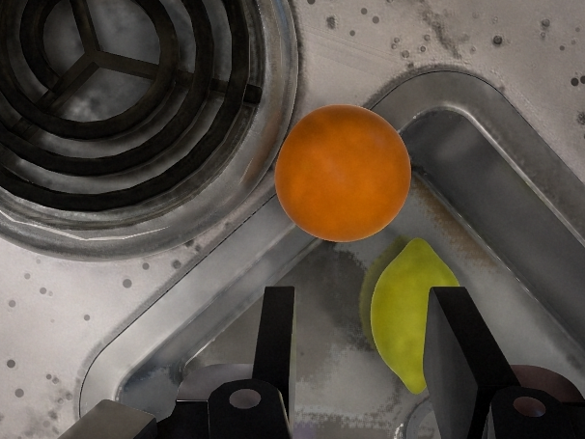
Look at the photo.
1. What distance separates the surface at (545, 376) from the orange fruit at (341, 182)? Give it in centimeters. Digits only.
9.2
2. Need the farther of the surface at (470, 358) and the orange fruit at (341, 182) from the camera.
orange fruit at (341, 182)
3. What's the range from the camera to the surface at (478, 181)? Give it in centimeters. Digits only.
26.9
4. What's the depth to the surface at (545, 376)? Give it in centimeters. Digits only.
11.6
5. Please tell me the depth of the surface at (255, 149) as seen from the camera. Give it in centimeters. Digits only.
22.7
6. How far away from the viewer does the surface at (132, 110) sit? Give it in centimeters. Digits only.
22.1
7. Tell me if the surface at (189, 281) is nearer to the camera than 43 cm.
Yes
